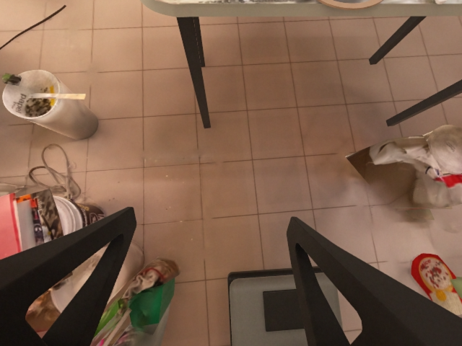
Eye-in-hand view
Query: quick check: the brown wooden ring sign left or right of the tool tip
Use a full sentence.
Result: The side of the gripper that the brown wooden ring sign is on is the right.
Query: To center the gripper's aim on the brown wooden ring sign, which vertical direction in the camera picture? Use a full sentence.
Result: To point right at the brown wooden ring sign, the image-frame shift for the gripper is up.
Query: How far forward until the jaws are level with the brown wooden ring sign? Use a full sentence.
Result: Only counting the approach direction, the brown wooden ring sign is forward of the fingertip plane by 32.2cm.
